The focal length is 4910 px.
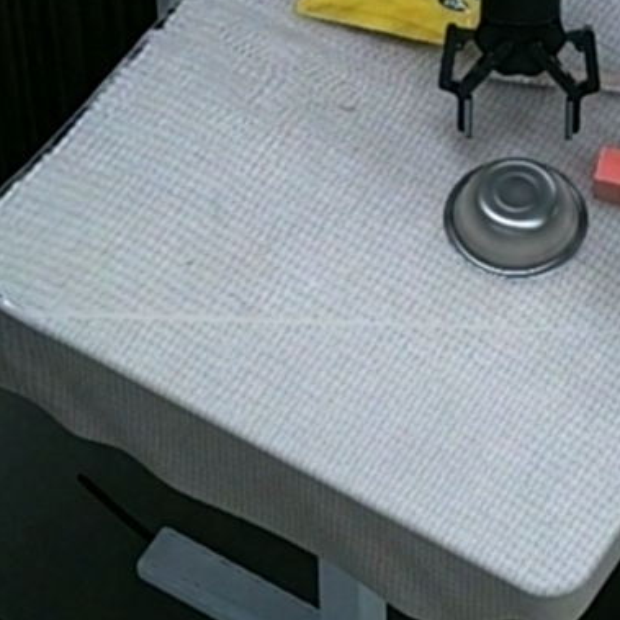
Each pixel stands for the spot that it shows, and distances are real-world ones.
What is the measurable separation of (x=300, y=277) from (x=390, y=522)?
26.1cm

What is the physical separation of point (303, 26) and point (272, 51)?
0.132ft

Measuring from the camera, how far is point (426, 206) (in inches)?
177.65

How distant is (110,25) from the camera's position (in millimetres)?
5179

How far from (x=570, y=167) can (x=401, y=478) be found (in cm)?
36.4

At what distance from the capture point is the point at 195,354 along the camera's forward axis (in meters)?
4.434

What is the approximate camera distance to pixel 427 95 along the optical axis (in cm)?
457.6

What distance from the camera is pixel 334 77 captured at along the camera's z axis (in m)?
4.588

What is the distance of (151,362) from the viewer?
4.430 meters

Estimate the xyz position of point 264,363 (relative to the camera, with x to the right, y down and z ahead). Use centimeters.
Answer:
(-4.1, 4.9, 442.8)

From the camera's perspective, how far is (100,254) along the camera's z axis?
449.1 cm

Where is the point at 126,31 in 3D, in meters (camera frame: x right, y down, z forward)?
(-0.195, -0.296, 5.225)

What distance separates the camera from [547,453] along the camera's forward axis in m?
4.375

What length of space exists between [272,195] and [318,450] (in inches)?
10.78
